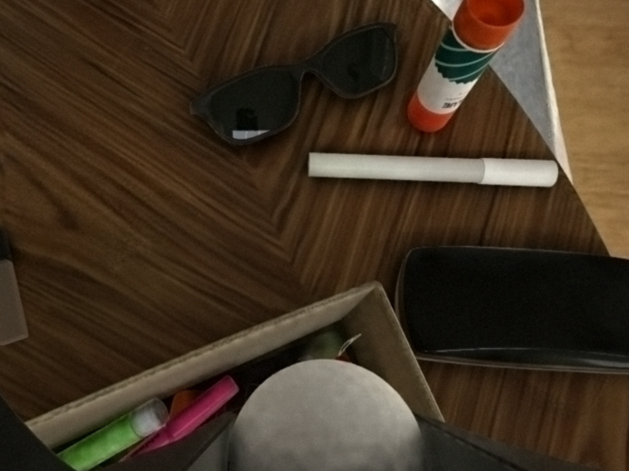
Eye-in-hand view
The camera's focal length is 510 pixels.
Operator: How much is the distance from the white marker located at (388, 166) to the black sunglasses located at (366, 66), in cm?
Robot: Around 6.6 cm
Operator: What's the z-distance of the glue stick located at (442, 89) from the camera, in cm?
Robot: Around 27.9 cm
Operator: depth of the white marker located at (388, 166)
Give it in cm.
Robot: Around 30.4 cm
Operator: Could you check if the black glasses case located at (471, 313) is closer to the camera than 50 cm? True or false?
Robot: True
Operator: Could you estimate how far the green tube located at (108, 440) is from the camera, in cm?
Robot: Around 22.6 cm
Operator: Between the point at (447, 320) and the black sunglasses located at (366, 66), which is at greater depth?
Robot: The black sunglasses located at (366, 66)
Operator: Checking: how far is the point at (624, 448) from my camera right now, in cm?
Robot: Around 28.9 cm
Operator: How far does the camera sit from the point at (555, 224), in cm?
Robot: Around 31.8 cm
